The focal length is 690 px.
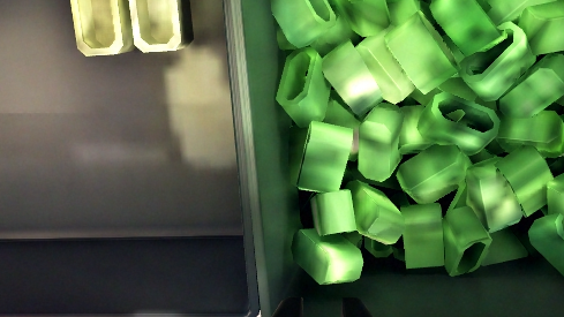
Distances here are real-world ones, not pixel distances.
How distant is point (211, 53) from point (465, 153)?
65 millimetres

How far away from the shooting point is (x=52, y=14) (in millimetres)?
174

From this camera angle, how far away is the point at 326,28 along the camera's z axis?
5.60 inches

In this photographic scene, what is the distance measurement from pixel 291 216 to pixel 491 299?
47 millimetres

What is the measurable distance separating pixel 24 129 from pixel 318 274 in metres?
0.09

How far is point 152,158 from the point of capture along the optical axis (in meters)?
0.18

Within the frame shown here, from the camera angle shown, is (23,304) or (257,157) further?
(23,304)

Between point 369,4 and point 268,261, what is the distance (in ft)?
0.18

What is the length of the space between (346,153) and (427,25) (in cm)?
3.3

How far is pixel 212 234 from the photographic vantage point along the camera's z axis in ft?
0.59

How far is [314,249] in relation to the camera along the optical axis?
0.14 metres

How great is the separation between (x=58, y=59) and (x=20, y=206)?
1.65 inches

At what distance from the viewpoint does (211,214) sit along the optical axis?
17.9cm

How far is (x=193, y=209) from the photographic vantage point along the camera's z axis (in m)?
0.18

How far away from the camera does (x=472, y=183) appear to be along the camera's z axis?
0.15 meters

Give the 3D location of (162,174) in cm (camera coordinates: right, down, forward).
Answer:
(-3.1, 0.4, 17.9)

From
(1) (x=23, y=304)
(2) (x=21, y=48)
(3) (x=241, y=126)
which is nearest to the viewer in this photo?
(3) (x=241, y=126)

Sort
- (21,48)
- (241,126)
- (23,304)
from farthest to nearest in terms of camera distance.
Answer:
(21,48)
(23,304)
(241,126)

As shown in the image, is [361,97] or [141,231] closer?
[361,97]

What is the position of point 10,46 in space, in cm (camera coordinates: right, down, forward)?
(-6.8, -2.8, 17.8)

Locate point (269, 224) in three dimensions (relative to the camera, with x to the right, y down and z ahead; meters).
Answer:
(-0.003, 0.013, 0.139)

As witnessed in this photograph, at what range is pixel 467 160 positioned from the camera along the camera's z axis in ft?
0.48
